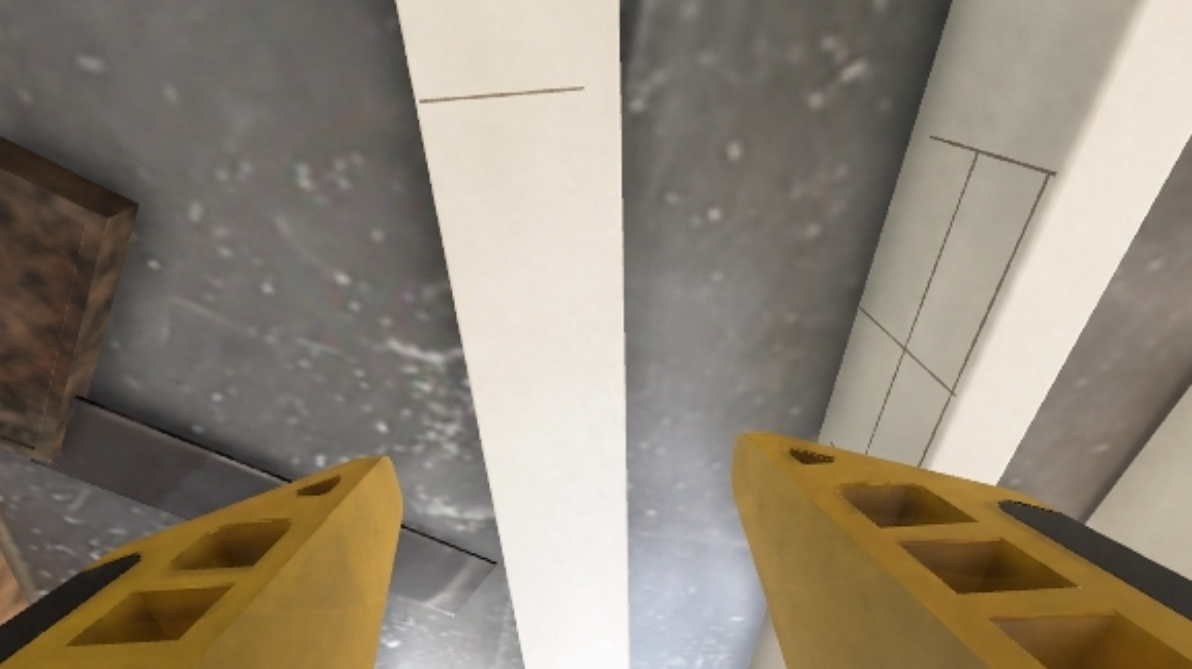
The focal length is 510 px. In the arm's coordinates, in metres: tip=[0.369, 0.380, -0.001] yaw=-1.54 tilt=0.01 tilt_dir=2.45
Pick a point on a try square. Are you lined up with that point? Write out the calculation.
Try square: pixel (32, 242)
Where the gripper would land: (560, 348)
Error right in the image ≈ -0.124 m
Error up in the image ≈ 0.033 m
Image right, in the arm's axes = (cos(yaw), sin(yaw)) = (cos(-1.54), sin(-1.54)) = (0.031, -1.000)
Image up, in the arm's axes = (-sin(yaw), cos(yaw)) = (1.000, 0.031)
Move = error right × image right + error up × image up = -0.124 × (0.031, -1.000) + 0.033 × (1.000, 0.031) = (0.029, 0.125) m
New position = tip + move = (0.369, 0.380) + (0.029, 0.125) = (0.398, 0.505) m
Distance to move = √(0.029² + 0.125²) = 0.128 m
Lined up (within 0.02 m)? 0.128 ≥ 0.02, so no
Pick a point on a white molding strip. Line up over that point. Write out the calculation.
White molding strip: pixel (550, 143)
Where the gripper would land: (560, 348)
Error right in the image ≈ 0.002 m
Error up in the image ≈ 0.050 m
Image right, in the arm's axes = (cos(yaw), sin(yaw)) = (cos(-1.54), sin(-1.54)) = (0.031, -1.000)
Image up, in the arm's axes = (-sin(yaw), cos(yaw)) = (1.000, 0.031)
Move = error right × image right + error up × image up = 0.002 × (0.031, -1.000) + 0.050 × (1.000, 0.031) = (0.050, 0.000) m
New position = tip + move = (0.369, 0.380) + (0.050, 0.000) = (0.419, 0.380) m
Distance to move = √(0.050² + 0.000²) = 0.050 m
Lined up to begin with (within 0.02 m)? 0.050 ≥ 0.02, so no
